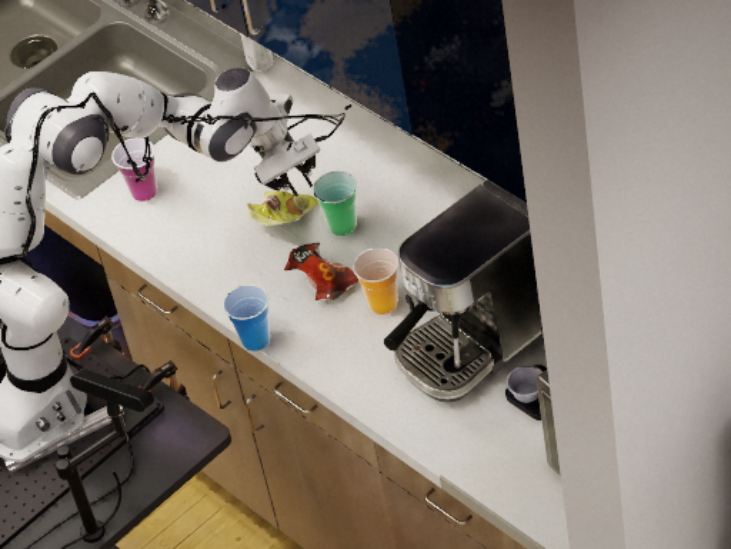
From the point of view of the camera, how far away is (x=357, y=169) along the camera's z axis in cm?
509.5

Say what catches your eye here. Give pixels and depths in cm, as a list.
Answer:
- low door (343, 483): 496.9 cm
- red snack bag (343, 276): 483.6 cm
- green plastic cup (337, 196): 496.7 cm

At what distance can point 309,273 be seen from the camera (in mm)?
4816

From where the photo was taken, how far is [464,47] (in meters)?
4.00

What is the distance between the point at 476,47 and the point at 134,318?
1566 millimetres

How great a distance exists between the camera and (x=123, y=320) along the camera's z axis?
17.569ft

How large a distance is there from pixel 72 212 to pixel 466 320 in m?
0.97

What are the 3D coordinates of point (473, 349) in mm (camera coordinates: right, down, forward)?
(210, 146, 4641)

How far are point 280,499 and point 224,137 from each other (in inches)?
41.56

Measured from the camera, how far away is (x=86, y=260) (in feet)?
18.91

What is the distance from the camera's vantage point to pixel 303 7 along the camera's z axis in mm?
4333

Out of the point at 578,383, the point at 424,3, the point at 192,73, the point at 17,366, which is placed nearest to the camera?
the point at 578,383

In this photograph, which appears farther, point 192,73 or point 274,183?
point 192,73

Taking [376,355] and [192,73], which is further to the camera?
[192,73]

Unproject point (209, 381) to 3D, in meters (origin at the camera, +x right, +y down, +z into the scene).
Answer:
(-0.341, 0.232, 5.183)

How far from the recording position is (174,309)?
505.2 centimetres

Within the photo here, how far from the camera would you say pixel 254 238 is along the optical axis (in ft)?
16.39

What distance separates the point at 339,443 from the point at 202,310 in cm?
39.1
